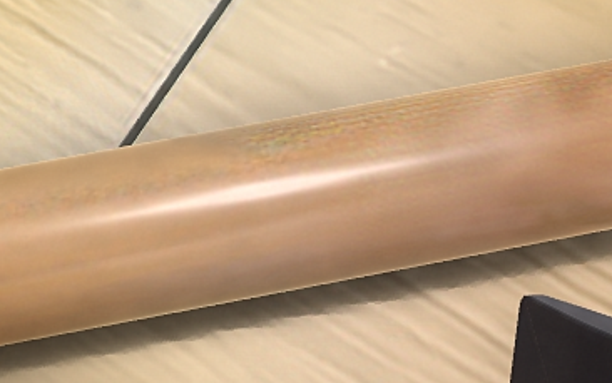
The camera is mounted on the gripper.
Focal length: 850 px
| depth reading for the surface at (311,347) | 16.6 cm. |
| the surface at (574,316)/the surface at (440,280) closer to camera | The surface at (574,316). |
| measured depth of the surface at (104,363) | 16.2 cm. |
